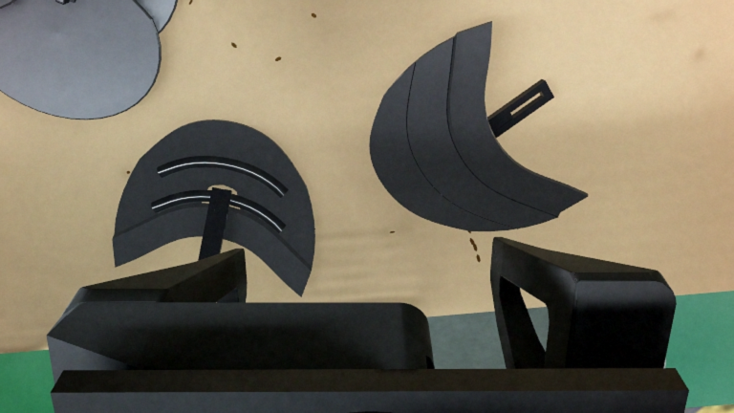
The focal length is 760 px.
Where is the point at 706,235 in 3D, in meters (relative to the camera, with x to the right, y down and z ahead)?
(0.131, 0.011, 0.292)

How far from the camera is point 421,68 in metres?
0.248

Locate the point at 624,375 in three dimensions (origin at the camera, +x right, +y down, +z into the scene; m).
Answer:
(0.042, 0.028, 0.125)

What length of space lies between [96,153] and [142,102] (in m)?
0.028

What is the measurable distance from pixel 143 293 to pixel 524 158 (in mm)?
170

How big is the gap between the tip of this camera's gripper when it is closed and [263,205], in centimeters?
7.5

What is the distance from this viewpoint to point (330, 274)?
0.985 ft

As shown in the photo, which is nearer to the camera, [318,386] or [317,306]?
[318,386]

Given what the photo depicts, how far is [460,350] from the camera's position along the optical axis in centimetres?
43.5

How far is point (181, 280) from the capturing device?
16.1 centimetres

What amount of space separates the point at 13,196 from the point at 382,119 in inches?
5.67

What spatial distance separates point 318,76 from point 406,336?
15.2 cm

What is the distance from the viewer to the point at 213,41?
0.862 ft

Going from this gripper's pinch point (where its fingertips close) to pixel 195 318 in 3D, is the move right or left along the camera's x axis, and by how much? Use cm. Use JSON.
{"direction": "left", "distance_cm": 3.3}

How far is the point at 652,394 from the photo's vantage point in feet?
0.398

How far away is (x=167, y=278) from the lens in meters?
0.163

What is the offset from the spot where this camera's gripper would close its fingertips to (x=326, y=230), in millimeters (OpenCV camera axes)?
(-16, -7, 66)

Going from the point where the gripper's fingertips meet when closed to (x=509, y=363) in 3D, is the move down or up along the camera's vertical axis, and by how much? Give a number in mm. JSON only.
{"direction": "down", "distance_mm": 25}

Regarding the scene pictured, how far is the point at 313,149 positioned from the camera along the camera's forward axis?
0.279 m

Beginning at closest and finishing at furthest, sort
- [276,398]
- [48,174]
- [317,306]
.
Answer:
[276,398] < [317,306] < [48,174]

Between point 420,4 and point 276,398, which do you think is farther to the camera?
point 420,4

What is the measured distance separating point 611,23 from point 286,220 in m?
0.136

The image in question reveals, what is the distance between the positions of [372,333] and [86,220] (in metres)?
0.190

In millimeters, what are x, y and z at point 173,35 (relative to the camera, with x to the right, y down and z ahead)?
(-67, -59, 262)

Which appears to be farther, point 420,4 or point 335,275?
point 335,275

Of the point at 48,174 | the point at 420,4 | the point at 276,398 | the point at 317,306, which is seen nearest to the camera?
the point at 276,398

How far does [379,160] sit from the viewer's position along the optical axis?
273 mm
